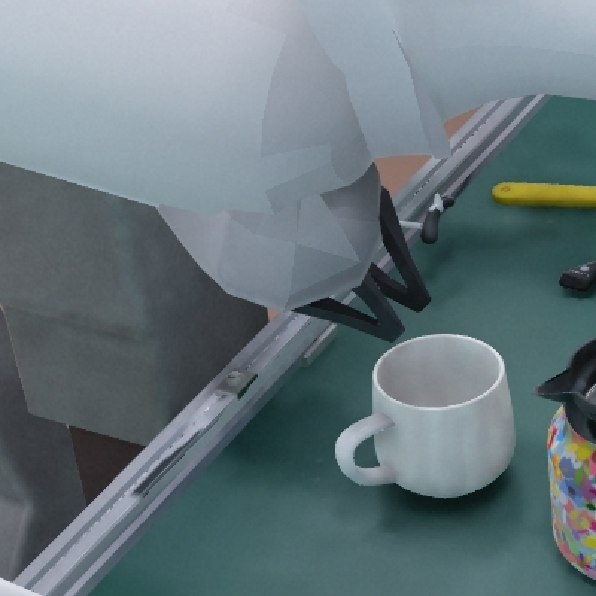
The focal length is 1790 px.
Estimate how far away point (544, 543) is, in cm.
114.0
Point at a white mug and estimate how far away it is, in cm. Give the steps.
Position in the image: (426, 398)
Opposite edges: (417, 493), (443, 333)
Apparent size = √((443 - 417)² + (493 - 333)²) = 162 px
True size ≈ 11.0 cm
Distance from the camera = focal length · true size / apparent size = 1790 · 11.0 / 162 = 121.5 cm
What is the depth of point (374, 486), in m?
1.21
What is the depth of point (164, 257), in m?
1.39
